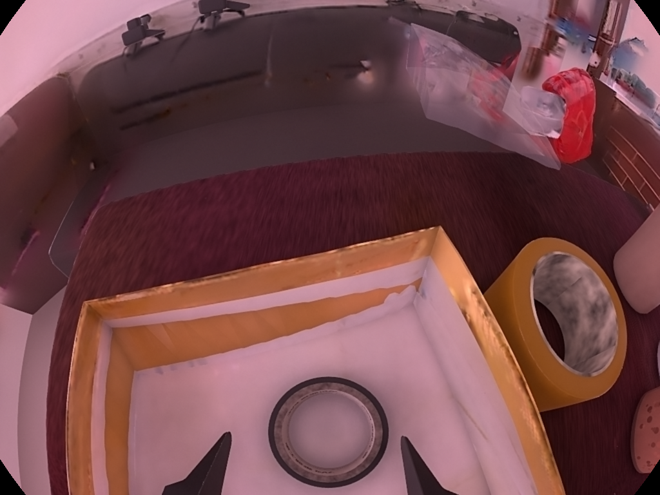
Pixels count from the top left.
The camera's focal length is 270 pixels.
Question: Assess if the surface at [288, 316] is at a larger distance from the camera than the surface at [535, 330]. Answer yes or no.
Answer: yes

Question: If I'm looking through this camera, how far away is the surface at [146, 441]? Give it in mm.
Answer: 110 millimetres

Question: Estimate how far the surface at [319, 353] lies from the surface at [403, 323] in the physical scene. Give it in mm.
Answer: 55 millimetres

